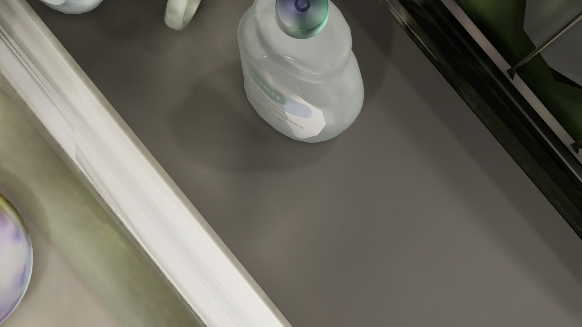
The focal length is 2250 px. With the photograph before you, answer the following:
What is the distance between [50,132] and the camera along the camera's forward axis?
1.481 metres

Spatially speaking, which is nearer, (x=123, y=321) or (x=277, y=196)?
(x=277, y=196)

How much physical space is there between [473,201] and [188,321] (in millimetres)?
223

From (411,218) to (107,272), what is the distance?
241mm

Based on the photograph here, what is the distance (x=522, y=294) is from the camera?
4.814ft

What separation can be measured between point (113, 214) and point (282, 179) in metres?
0.114

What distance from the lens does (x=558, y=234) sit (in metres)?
1.476

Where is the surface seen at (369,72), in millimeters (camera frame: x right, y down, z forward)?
(52, -61, 1496)

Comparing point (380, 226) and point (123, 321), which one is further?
point (123, 321)

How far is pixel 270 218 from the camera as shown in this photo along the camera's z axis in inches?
58.04

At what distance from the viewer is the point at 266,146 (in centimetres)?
148.4

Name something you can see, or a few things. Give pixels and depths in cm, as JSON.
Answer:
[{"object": "clear bottle", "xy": [314, 82], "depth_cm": 133.6}]

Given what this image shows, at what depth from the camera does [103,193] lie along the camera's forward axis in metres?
1.473

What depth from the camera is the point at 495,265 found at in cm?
147.1

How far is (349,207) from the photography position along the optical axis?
4.846 feet

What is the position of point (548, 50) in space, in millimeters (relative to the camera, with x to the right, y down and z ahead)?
(163, -72, 1422)

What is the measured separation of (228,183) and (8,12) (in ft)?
0.608
